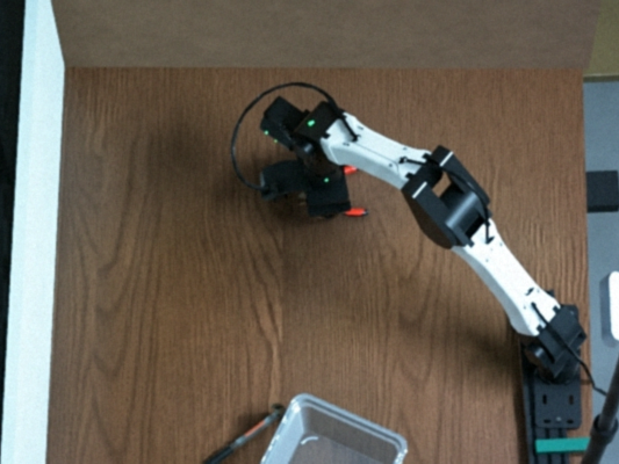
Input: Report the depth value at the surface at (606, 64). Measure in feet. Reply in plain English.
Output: About 14.9 feet from the camera.
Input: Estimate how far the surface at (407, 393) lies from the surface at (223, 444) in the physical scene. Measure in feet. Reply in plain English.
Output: approx 1.0 feet
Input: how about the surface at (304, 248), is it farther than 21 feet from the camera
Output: Nope
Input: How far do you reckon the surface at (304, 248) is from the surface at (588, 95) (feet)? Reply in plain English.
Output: About 3.6 feet apart.
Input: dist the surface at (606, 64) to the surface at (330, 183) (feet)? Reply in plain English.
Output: Around 1.8 feet, point to point.
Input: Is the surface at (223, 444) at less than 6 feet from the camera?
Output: Nope
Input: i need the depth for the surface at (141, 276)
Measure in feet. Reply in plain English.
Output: The depth is 14.4 feet.
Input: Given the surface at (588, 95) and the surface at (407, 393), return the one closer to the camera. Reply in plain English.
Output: Looks like the surface at (407, 393).
